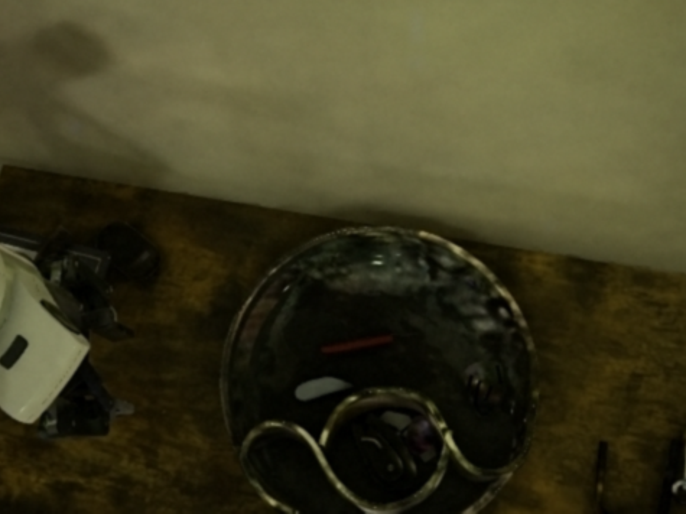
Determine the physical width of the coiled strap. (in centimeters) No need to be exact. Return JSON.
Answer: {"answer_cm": 4}
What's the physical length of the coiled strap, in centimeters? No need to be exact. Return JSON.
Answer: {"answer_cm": 7}
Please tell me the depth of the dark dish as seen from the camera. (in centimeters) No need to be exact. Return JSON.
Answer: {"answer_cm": 92}
